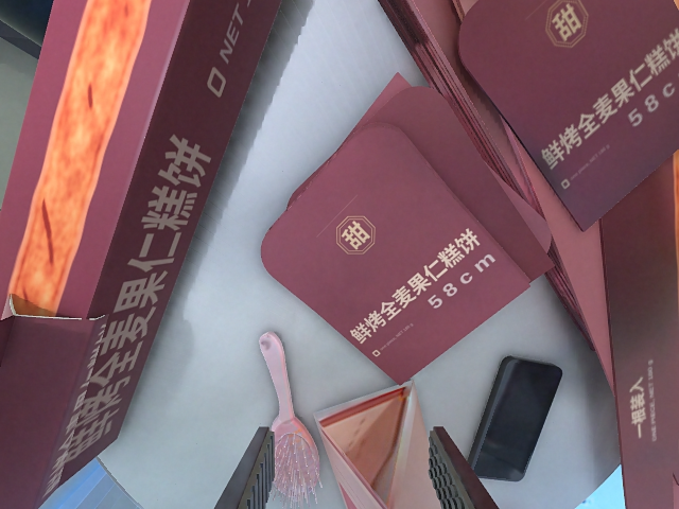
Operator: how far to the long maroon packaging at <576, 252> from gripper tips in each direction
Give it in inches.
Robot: right: 8.1 inches; up: 3.6 inches; forward: 3.4 inches
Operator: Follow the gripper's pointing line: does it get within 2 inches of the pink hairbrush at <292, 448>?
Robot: no
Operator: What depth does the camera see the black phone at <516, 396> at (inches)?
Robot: approximately 9.4 inches
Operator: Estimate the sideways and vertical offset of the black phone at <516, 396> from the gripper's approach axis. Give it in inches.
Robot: right: 7.4 inches; down: 2.6 inches
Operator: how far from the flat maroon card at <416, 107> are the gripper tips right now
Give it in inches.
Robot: approximately 8.6 inches
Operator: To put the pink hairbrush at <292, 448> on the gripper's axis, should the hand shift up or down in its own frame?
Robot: down
